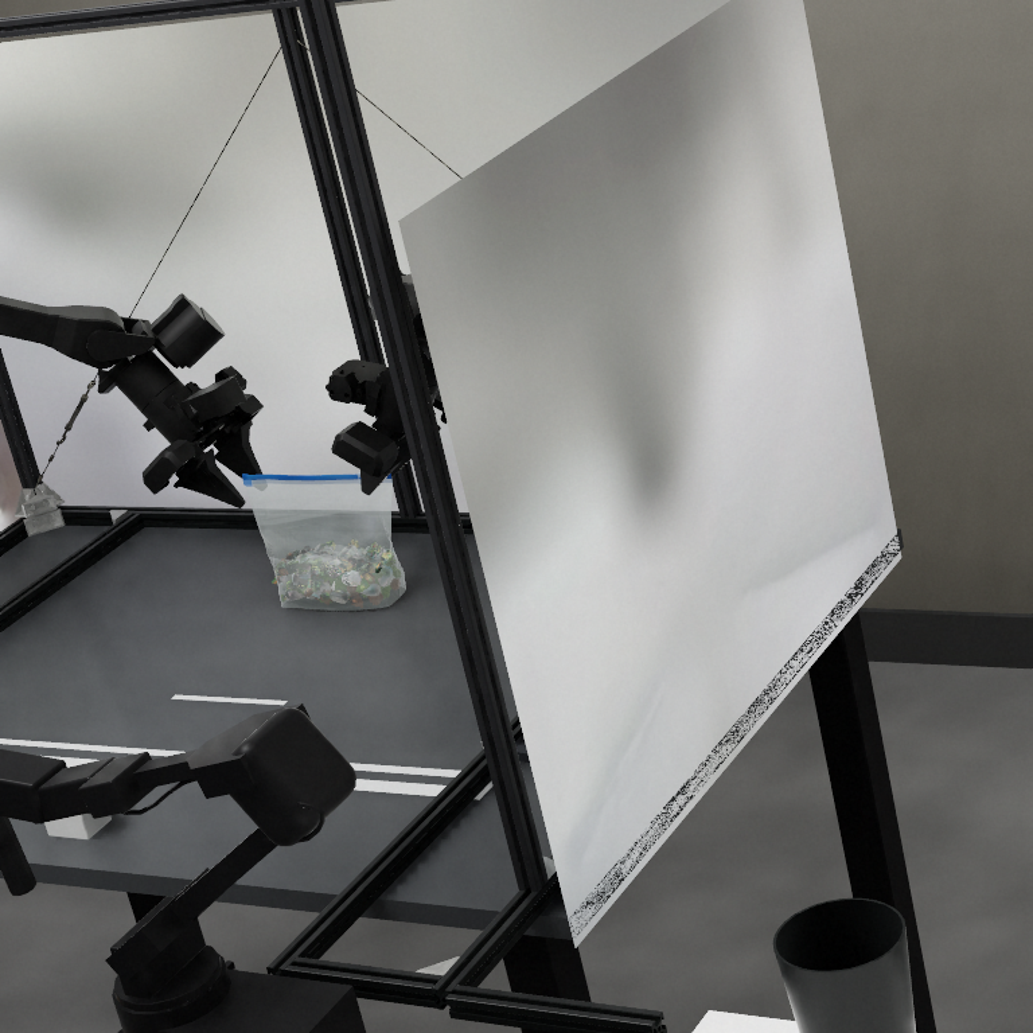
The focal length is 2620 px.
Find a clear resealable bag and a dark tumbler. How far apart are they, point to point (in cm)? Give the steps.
Clear resealable bag: at (303, 537), depth ≈ 294.2 cm
Dark tumbler: at (849, 939), depth ≈ 185.1 cm
Gap across the image ≈ 54.8 cm
Depth gap = 294.2 - 185.1 = 109.1 cm
Straight-line distance = √(gap across the image² + depth gap²) = √(54.8² + 109.1²) = 122.1 cm
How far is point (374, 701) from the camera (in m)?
2.72
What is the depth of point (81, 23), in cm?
302.9
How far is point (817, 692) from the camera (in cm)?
286.3
